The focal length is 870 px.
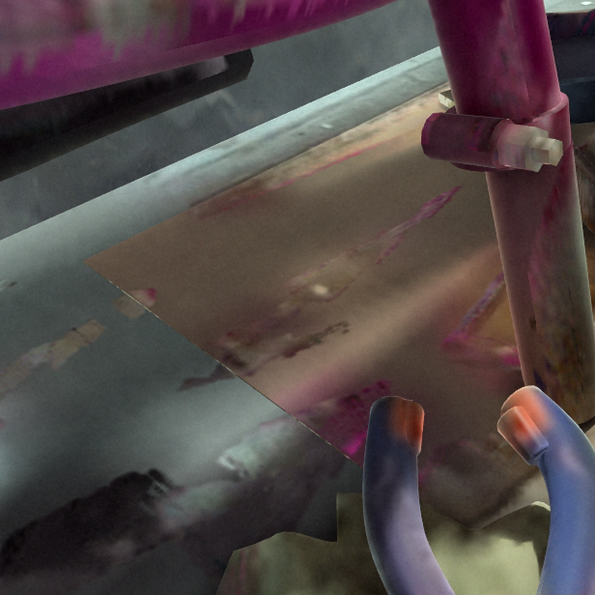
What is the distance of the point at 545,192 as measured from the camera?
0.242 metres

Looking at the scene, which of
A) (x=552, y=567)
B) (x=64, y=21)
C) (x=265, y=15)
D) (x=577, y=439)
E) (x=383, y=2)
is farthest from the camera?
(x=577, y=439)

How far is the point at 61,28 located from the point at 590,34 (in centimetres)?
50.0

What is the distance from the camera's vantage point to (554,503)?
222 mm

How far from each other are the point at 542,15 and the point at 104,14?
0.159m

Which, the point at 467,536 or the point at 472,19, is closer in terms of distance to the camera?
the point at 472,19

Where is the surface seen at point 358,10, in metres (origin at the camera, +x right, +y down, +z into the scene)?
(0.009, -0.044, 0.132)

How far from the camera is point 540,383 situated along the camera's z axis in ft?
0.937

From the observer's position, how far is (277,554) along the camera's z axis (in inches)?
9.32

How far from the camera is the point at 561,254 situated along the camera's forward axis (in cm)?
25.4

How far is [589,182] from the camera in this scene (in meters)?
0.353

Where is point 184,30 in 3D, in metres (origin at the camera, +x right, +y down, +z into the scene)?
(-0.013, -0.031, 0.100)

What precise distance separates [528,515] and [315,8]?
6.95 inches

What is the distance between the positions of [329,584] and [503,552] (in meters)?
0.049

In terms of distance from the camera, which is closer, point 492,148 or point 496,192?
point 492,148

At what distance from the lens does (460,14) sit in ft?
0.704

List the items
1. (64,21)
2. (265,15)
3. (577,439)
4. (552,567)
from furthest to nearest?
(577,439)
(552,567)
(265,15)
(64,21)

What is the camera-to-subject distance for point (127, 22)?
9.3 cm

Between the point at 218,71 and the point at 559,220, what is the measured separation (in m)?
0.128

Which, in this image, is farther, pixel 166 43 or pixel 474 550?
pixel 474 550

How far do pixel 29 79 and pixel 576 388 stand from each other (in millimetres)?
235

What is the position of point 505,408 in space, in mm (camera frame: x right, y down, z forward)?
(58, 31, 242)

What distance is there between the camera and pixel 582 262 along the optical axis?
10.30 inches
